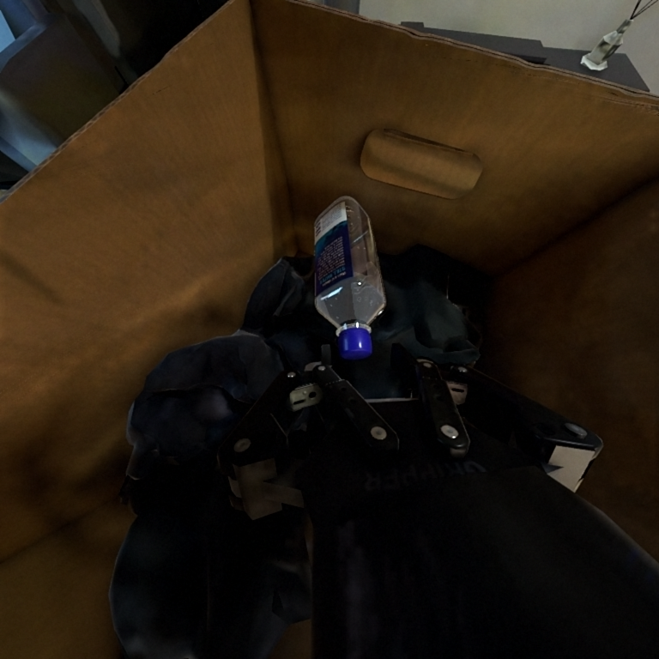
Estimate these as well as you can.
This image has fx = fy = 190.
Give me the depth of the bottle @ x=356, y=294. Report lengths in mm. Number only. 166
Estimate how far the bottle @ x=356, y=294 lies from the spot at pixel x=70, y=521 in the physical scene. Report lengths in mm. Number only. 281
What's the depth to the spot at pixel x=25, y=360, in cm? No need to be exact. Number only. 10
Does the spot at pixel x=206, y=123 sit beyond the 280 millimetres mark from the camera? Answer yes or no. No.
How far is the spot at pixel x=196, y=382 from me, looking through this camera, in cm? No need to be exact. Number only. 19
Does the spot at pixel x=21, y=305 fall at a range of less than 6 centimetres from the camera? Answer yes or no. No.
